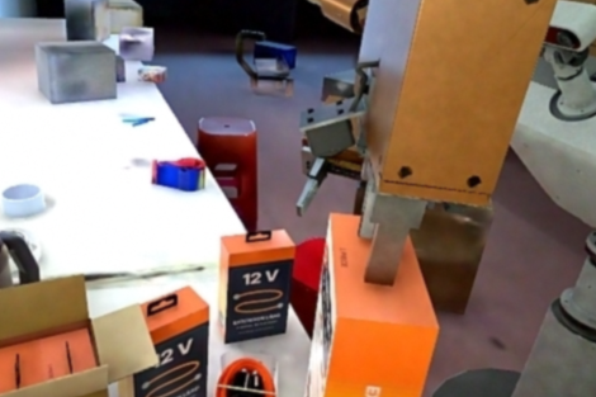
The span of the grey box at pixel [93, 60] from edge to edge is 31 centimeters.
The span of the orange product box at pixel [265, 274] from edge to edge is 12 centimeters.
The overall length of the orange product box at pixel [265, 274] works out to 19 centimeters.
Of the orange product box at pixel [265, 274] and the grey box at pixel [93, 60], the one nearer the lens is the orange product box.
